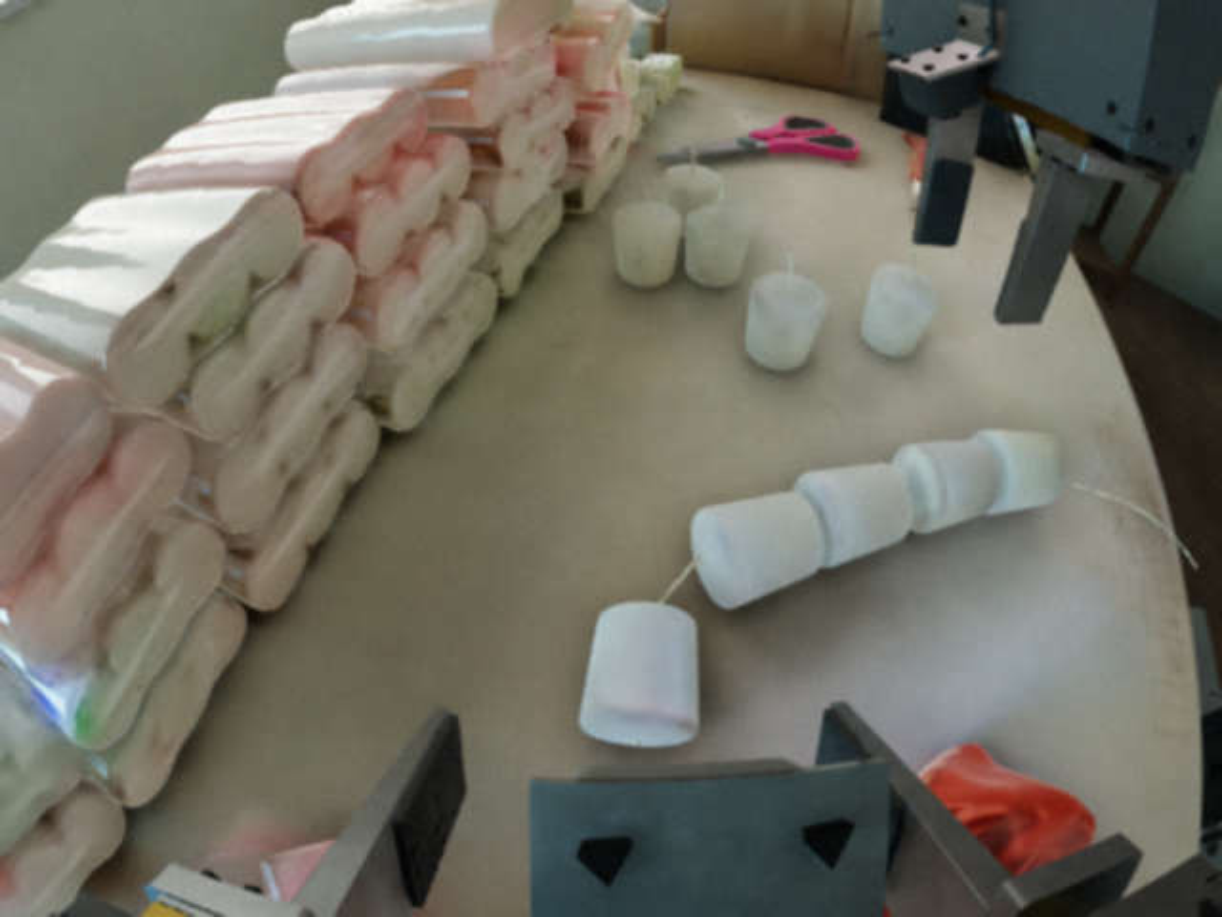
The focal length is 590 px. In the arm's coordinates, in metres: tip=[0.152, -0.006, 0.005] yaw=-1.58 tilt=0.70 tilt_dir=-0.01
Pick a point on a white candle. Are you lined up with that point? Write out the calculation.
White candle: pixel (629, 686)
Where the gripper would land if it went straight down: (635, 780)
Offset right in the image: about -0.002 m
Offset up in the image: about 0.025 m
Image right, in the arm's axes = (cos(yaw), sin(yaw)) = (cos(-1.58), sin(-1.58)) = (-0.009, -1.000)
Image up, in the arm's axes = (-sin(yaw), cos(yaw)) = (1.000, -0.009)
Move = offset right * image right + offset up * image up = -0.002 * (-0.009, -1.000) + 0.025 * (1.000, -0.009) = (0.025, 0.002) m
New position = tip + move = (0.152, -0.006) + (0.025, 0.002) = (0.177, -0.004) m
Length of the move = sqrt(0.025^2 + 0.002^2) = 0.025 m
Lined up (within 0.02 m)? 0.025 >= 0.02, so no
